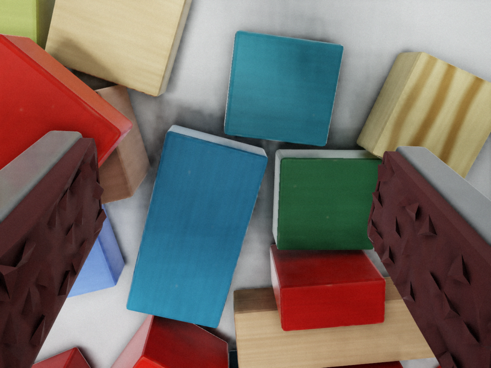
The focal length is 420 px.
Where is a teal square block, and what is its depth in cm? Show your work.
Position in the image: (294, 92)
Endpoints: (229, 81), (335, 96)
Apparent size = sqrt((335 - 229)**2 + (96 - 81)**2) = 107 px
True size ~ 2.9 cm
Distance from the camera = focal length * true size / apparent size = 420 * 2.9 / 107 = 11.4 cm
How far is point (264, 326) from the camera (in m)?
0.134
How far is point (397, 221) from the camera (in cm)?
6.4
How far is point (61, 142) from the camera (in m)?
0.064
